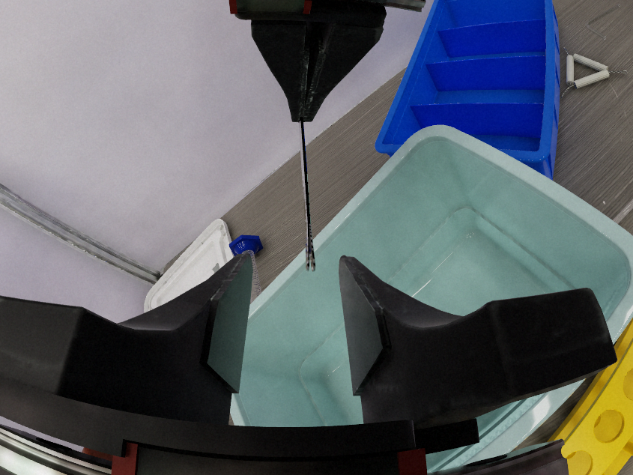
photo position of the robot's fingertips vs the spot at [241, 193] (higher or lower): lower
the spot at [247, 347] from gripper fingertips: 20 cm
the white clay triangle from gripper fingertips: 43 cm
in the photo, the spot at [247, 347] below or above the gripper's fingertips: below
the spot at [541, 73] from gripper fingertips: 40 cm
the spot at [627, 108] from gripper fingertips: 43 cm
